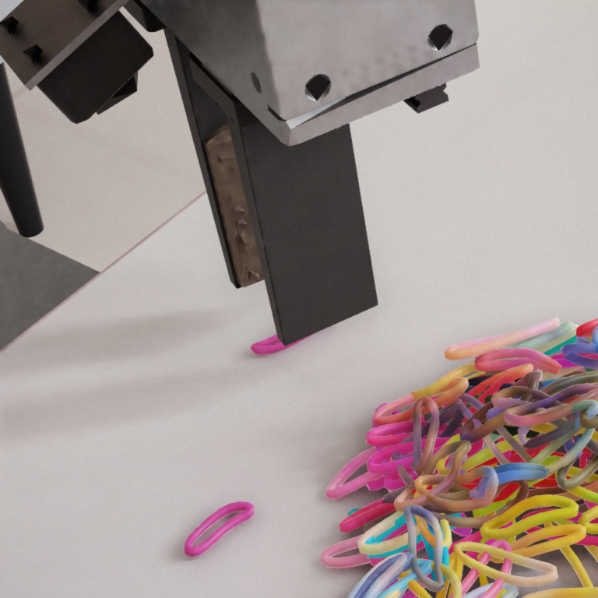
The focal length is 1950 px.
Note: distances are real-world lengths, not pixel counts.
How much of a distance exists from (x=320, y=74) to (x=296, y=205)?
0.086m

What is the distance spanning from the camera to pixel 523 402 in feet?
1.417

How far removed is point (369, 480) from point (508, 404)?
3.8 cm

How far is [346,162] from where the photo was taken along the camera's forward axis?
0.450 meters

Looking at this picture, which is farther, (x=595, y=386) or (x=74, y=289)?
(x=74, y=289)

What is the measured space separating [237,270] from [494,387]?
80mm

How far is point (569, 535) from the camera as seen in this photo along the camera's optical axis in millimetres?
417

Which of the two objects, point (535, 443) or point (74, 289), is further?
point (74, 289)

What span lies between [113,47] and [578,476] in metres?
0.137

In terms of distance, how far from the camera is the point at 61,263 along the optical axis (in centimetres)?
79.3

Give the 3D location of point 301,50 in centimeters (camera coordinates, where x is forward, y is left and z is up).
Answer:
(36.2, -0.1, 4.6)

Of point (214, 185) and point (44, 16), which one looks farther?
point (214, 185)

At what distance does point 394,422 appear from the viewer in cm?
45.2

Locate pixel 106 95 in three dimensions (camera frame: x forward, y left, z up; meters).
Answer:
(0.421, 0.042, 0.044)

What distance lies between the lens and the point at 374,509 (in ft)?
1.429

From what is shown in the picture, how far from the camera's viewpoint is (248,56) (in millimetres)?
371

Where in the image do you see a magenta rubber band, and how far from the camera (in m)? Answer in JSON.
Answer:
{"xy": [209, 521], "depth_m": 0.448}

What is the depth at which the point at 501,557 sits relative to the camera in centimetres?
41.9
